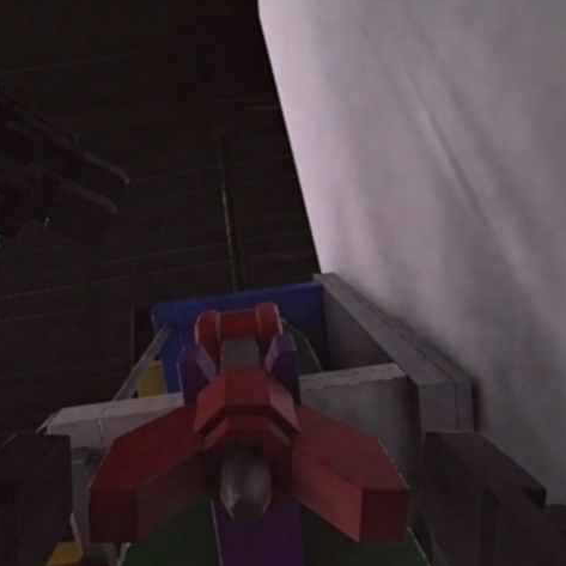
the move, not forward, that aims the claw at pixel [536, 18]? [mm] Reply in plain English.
Aiming the tool tip at pixel [536, 18] without moving forward requires 56 mm to the right and 83 mm up.
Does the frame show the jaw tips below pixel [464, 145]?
Yes.
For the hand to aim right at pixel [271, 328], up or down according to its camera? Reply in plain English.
In the wrist camera frame, the gripper points at pixel [271, 328] by going up.
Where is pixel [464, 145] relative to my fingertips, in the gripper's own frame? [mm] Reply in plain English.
Measured from the fingertips in gripper coordinates, pixel [464, 145] lies 59 mm to the right, 65 mm up and 52 mm forward.
